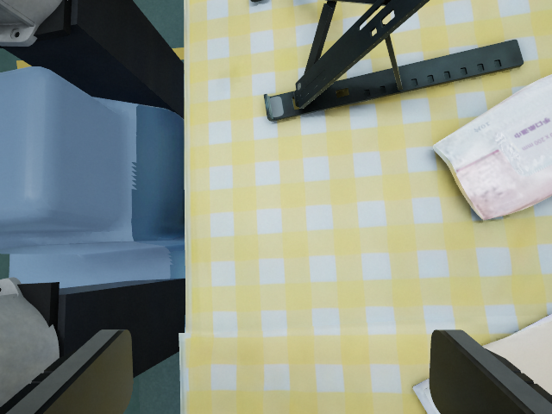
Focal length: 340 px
Q1. Along the tool's pointing axis, how far past the tip is the black laptop stand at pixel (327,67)? Report lengths in millimeters.
A1. 232

Q2. Please find the distance between the spot at pixel (503,254) and the gripper's fingertips. Report lengths in millimeters.
A2. 314

Q3. up or down, gripper frame, gripper line to the black laptop stand, how far
Report lengths in millimeters. Positive means down.
A3. -153

Q4. How far must the arm move sideways so the gripper is aligned with the black laptop stand? Report lengths in millimeters. Count right as positive.
A4. +47

Q5. Could you work out how far sideways the hand needs to shift to line up with the spot at pixel (420,210)? Report lengths in millimeters. Use signs: + is right.
A5. +146

